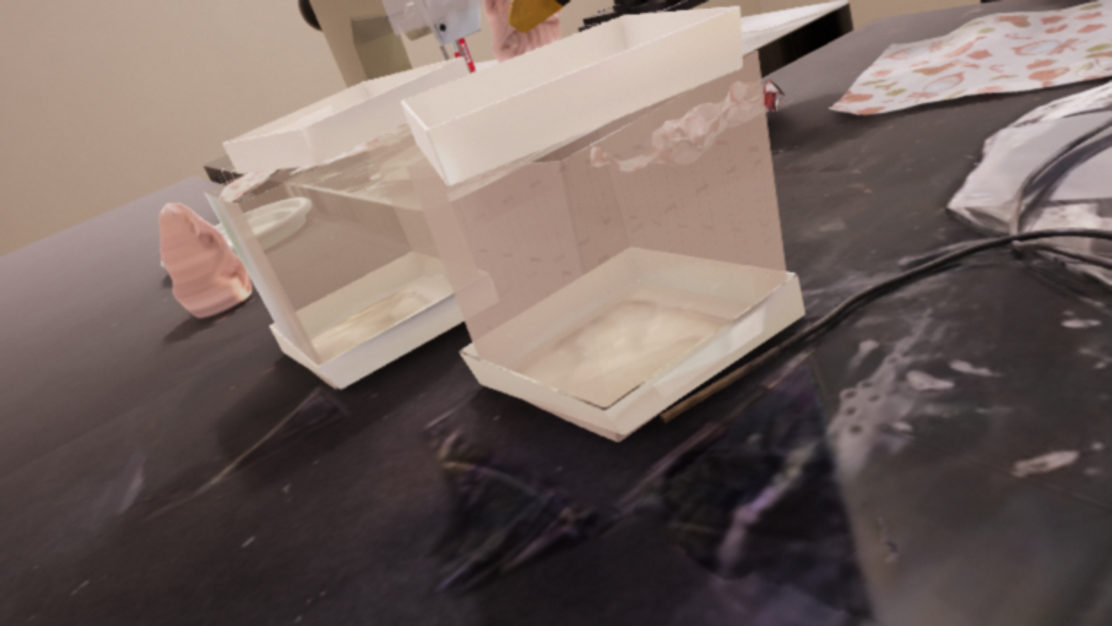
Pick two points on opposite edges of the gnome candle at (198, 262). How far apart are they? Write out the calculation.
True size ≈ 8.5 cm
Edges: (165, 207), (226, 309)
Size in pixels = sqrt((226 - 165)^2 + (309 - 207)^2) = 119 px
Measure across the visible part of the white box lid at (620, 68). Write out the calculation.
True size ≈ 10.5 cm
Edges: (418, 146), (741, 22)
Size in pixels = sqrt((741 - 418)^2 + (146 - 22)^2) = 346 px
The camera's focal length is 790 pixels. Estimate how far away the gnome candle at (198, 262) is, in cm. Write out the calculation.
Distance from the camera = focal length * true size / size in pixels = 790 * 8.5 / 119 = 56.4 cm
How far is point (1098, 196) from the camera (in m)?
0.31
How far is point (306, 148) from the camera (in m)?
0.37
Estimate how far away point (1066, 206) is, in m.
0.31
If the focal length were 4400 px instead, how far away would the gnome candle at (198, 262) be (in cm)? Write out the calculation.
Distance from the camera = focal length * true size / size in pixels = 4400 * 8.5 / 119 = 314.3 cm
